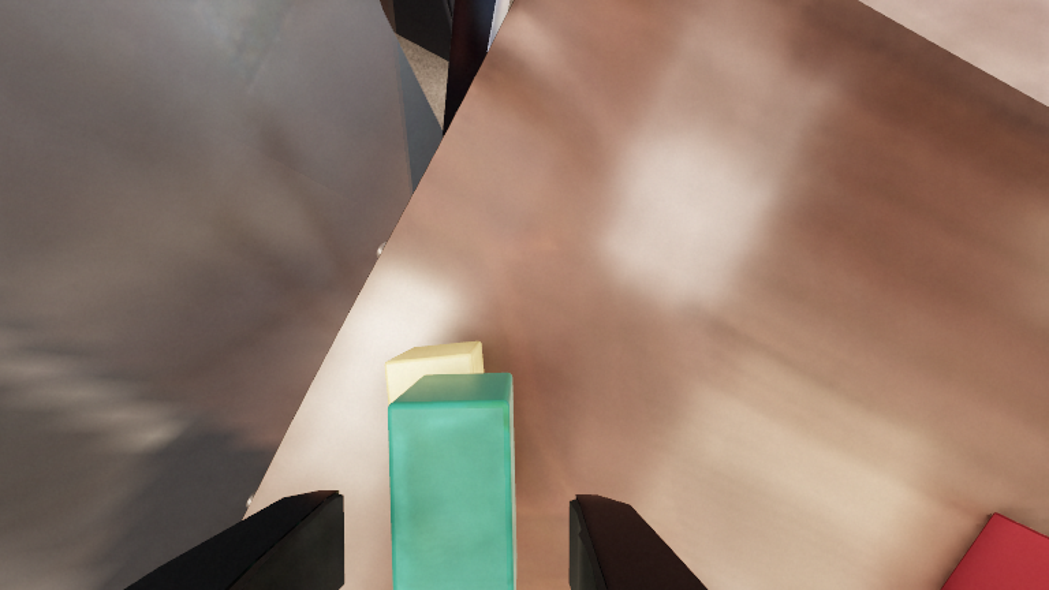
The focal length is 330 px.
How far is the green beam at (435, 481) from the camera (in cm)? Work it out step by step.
Physical size ≈ 3.0 cm
Opposite edges: (389, 483), (514, 480)
Size in pixels = sqrt((514 - 389)^2 + (483 - 480)^2) = 125 px
Distance = focal length * physical size / size in pixels = 330 * 3.0 / 125 = 7.9 cm
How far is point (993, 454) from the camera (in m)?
0.14
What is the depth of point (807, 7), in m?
0.14
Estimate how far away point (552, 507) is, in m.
0.14
